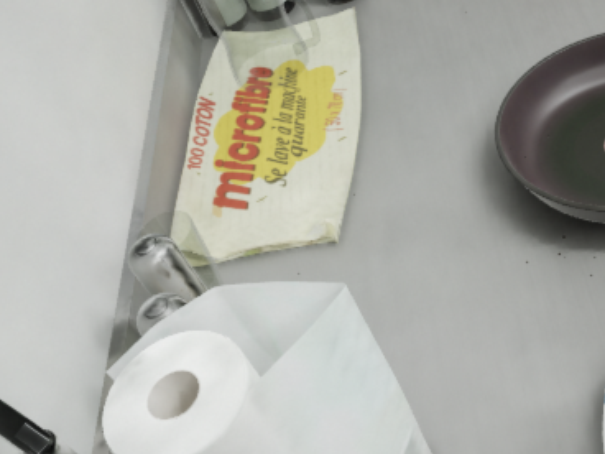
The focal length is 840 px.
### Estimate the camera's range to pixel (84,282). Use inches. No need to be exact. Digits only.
36

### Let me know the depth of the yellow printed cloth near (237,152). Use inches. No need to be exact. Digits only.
49

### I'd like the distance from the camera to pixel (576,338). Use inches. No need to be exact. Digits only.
33

